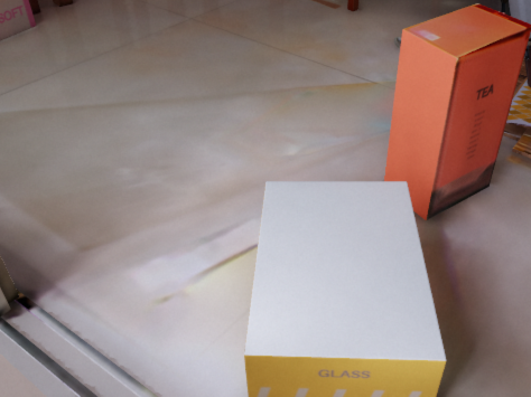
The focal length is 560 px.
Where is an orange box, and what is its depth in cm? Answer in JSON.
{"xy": [440, 107], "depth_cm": 79.9}
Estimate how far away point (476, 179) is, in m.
0.96
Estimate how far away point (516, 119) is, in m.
1.10
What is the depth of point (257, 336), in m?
0.59
